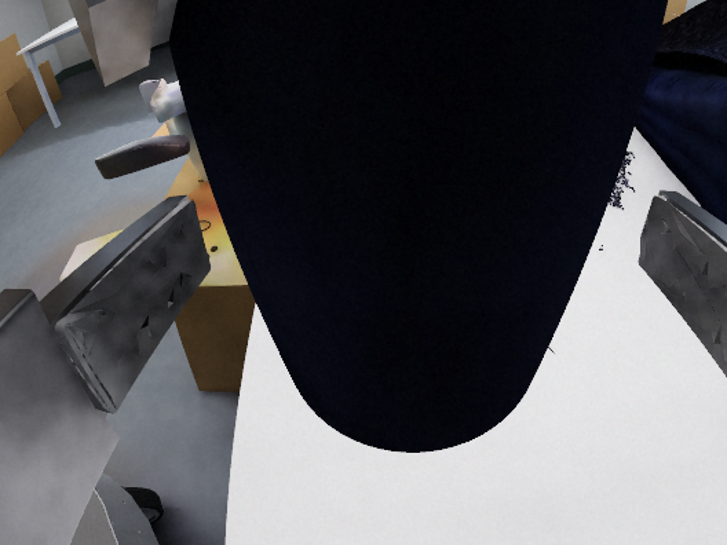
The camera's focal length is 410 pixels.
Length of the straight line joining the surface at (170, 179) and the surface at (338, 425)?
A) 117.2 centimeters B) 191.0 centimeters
B

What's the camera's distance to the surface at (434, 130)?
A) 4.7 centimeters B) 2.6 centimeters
B

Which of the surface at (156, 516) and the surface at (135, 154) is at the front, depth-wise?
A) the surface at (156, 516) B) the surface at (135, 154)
B

